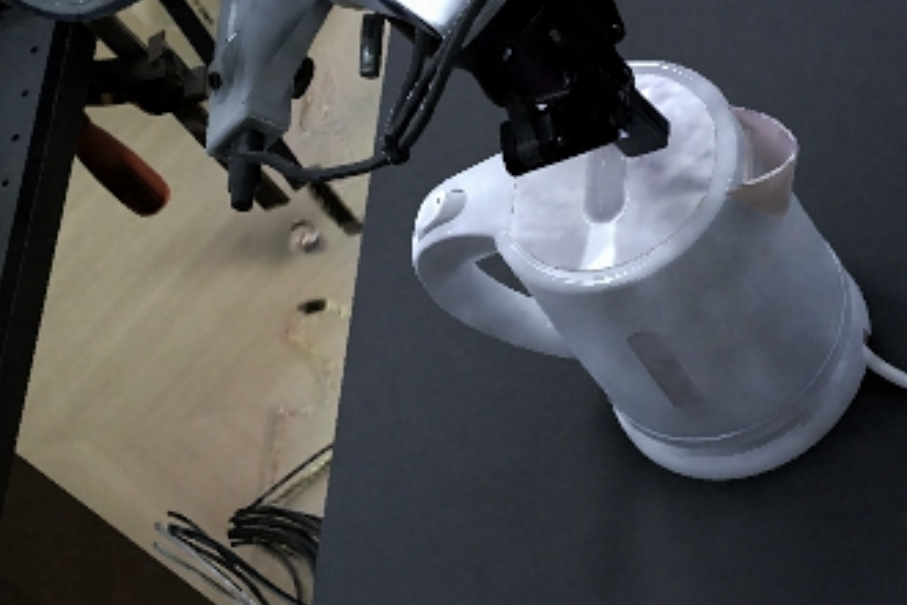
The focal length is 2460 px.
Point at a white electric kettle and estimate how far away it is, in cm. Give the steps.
Location: (746, 323)
Edge pixels: (581, 362), (740, 107)
Size in the image = sqrt((740 - 581)^2 + (362 - 107)^2) = 301 px
Physical size: about 14.3 cm
Distance from the camera = focal length * physical size / size in the image = 2460 * 14.3 / 301 = 116.9 cm
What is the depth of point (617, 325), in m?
1.110
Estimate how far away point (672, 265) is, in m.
1.080
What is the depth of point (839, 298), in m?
1.193
